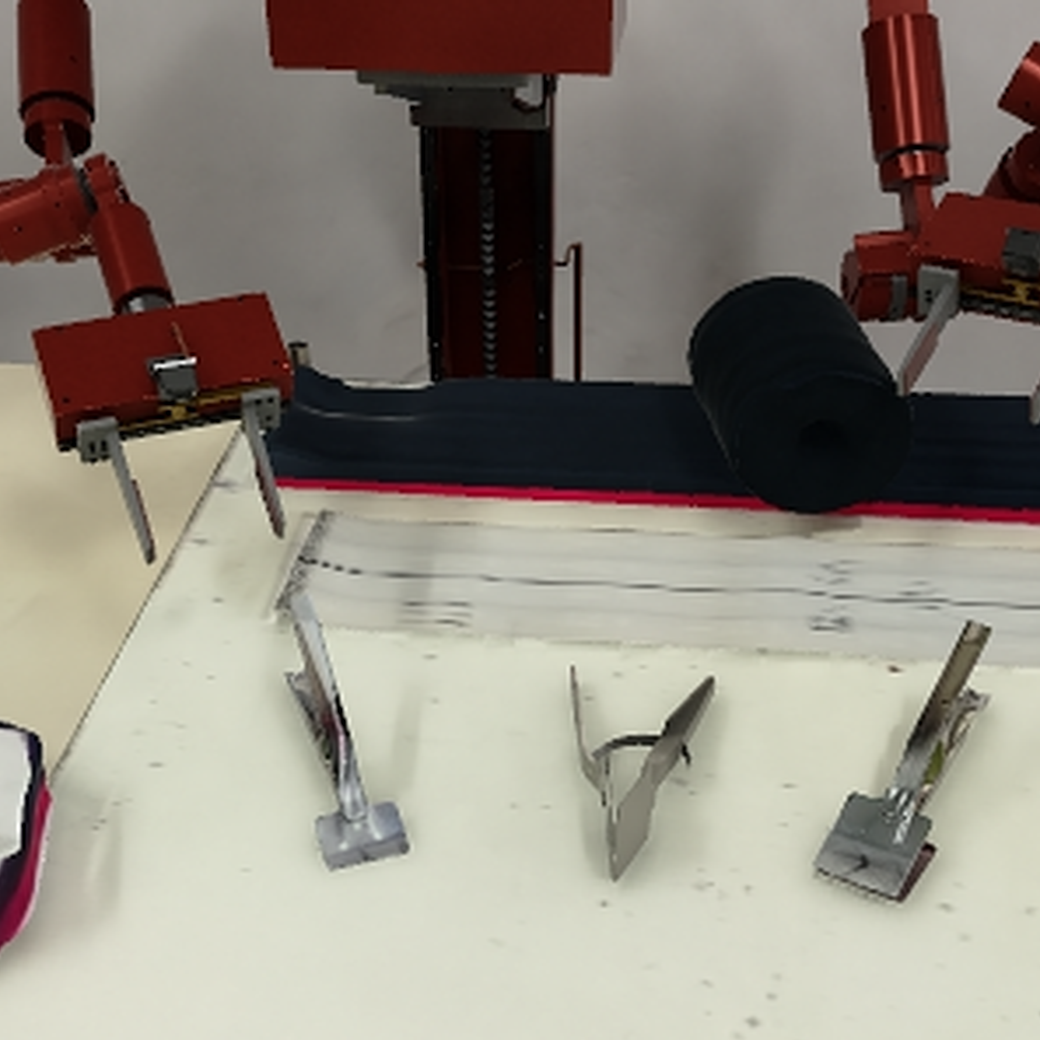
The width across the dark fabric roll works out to 0.4 feet.
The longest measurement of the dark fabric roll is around 0.6 feet.
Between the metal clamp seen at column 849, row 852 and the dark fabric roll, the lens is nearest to the metal clamp.
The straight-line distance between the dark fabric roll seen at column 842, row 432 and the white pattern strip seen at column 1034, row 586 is 0.6 feet.
